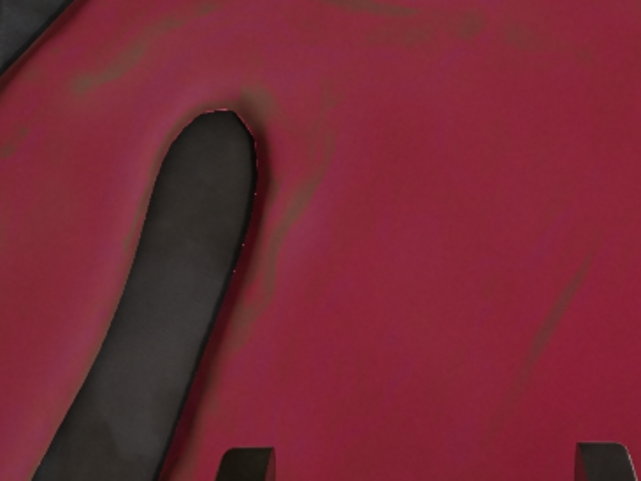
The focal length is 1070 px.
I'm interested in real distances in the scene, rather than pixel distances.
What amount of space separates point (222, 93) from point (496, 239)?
0.488 ft

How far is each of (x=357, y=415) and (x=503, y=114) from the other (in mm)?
162

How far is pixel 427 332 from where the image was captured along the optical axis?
20.04 inches

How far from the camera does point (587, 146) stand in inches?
20.87

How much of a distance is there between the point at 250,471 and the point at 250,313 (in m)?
0.351

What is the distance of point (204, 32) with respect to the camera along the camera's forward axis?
50.3 cm

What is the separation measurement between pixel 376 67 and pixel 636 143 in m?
0.140

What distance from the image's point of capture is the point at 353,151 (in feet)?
1.672

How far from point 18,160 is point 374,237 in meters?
0.163

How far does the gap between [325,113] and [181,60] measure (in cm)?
7.1

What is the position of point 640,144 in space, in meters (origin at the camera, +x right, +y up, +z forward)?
(0.164, 0.049, 0.535)

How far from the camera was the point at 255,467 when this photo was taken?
0.481 feet

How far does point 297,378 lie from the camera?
0.497 m

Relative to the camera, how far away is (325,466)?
1.629ft

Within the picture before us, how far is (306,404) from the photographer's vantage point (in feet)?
1.631

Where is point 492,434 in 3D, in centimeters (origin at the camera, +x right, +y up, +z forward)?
(8.2, -9.2, 51.0)

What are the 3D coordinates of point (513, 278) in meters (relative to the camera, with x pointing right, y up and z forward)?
(0.094, -0.018, 0.518)

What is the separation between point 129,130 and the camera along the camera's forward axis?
493 millimetres
